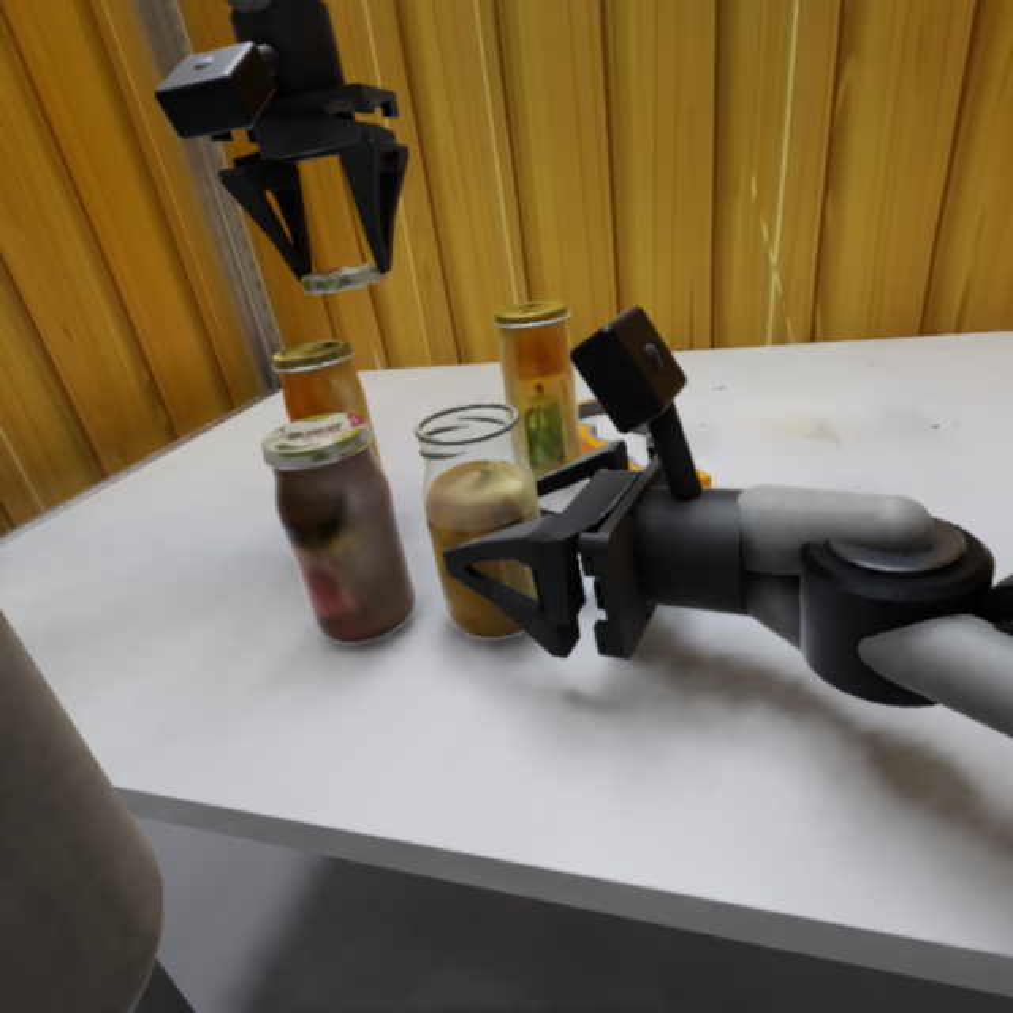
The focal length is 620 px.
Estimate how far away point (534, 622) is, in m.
0.293
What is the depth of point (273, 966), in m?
0.910
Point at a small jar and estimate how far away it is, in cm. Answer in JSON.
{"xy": [318, 518], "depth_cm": 32.0}
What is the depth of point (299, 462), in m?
0.309
